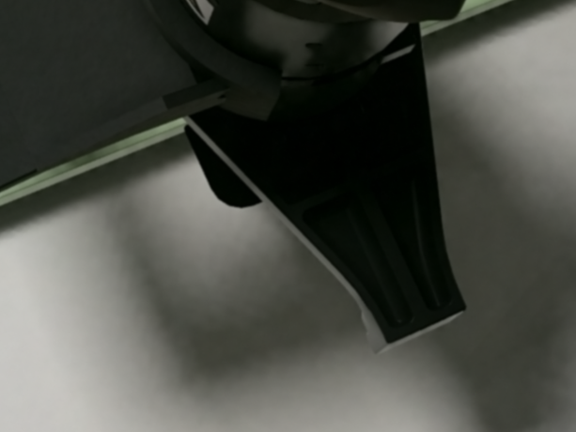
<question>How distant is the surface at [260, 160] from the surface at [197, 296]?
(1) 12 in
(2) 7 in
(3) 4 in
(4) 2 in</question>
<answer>3</answer>
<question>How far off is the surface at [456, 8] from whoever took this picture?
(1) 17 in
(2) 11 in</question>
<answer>1</answer>
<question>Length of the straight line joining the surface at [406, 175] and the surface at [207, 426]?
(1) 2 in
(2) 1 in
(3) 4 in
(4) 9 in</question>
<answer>3</answer>
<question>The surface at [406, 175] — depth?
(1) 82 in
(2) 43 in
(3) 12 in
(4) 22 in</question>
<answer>4</answer>
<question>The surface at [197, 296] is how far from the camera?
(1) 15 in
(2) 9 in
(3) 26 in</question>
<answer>3</answer>
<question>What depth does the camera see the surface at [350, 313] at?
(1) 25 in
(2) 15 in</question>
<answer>1</answer>
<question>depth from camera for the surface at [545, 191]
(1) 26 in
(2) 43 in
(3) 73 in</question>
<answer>1</answer>
